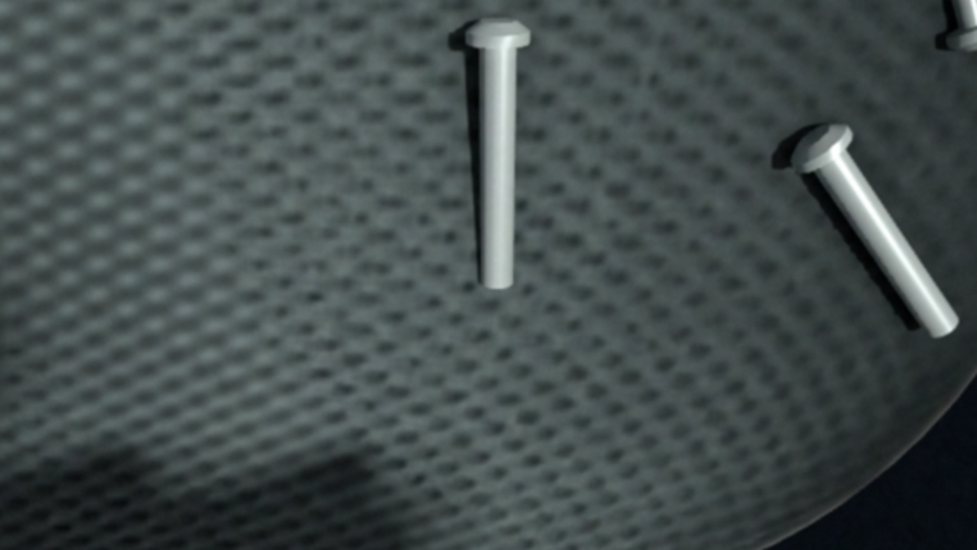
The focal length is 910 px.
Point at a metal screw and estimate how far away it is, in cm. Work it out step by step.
Pixel: (499, 67)
Endpoints: (497, 18), (497, 288)
Span in pixels = 288 − 18 = 270 px
Real span ≈ 3.5 cm
Depth = focal length × real span / span in pixels = 910 × 3.5 / 270 = 11.8 cm
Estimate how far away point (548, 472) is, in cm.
14.5
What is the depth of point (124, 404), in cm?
14.1
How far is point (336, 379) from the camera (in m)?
0.139
